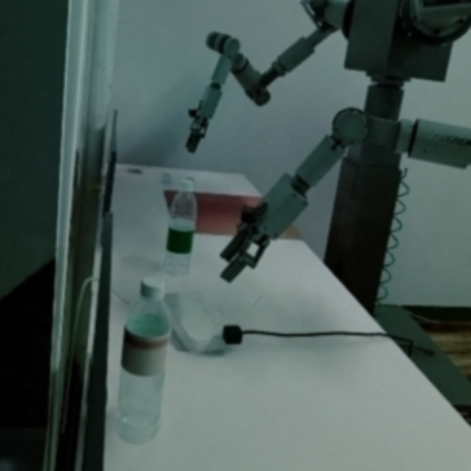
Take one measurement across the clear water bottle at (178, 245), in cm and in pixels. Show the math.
True size ≈ 19.9 cm
Edge pixels: (175, 276), (186, 191)
Size in the image = √((186 - 175)² + (276 - 191)²) = 86 px
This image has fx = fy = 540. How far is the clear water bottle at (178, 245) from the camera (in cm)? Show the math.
Distance from the camera = focal length · true size / size in the image = 540 · 19.9 / 86 = 125.0 cm
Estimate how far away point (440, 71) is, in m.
1.361
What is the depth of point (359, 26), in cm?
155.9
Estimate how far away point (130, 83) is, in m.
2.314
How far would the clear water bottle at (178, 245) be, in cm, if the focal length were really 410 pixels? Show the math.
Distance from the camera = focal length · true size / size in the image = 410 · 19.9 / 86 = 94.9 cm
